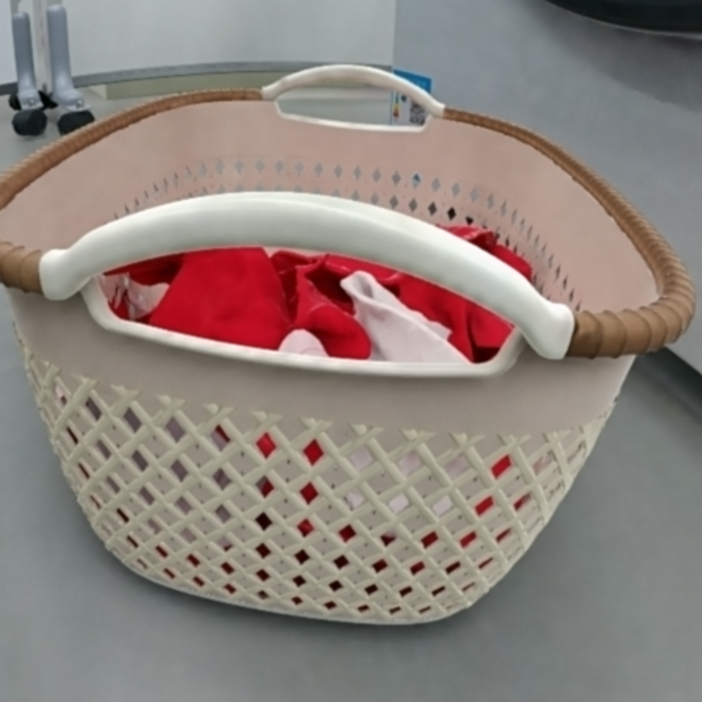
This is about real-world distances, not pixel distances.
spatial distance the spot at pixel [588, 379] to the spot at pixel [435, 182] = 48 centimeters
distance the laundry basket at [45, 242] to the spot at pixel [676, 514] = 34 centimeters
camera range to the laundry basket at [45, 242] = 21 centimeters
lens-to-spot at pixel [435, 182] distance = 59 centimeters
est. distance the spot at pixel [267, 70] to the spot at pixel [330, 692] = 120 centimeters
depth reading for the spot at pixel [676, 514] = 30 centimeters
distance camera to the spot at pixel [196, 41] = 105 centimeters
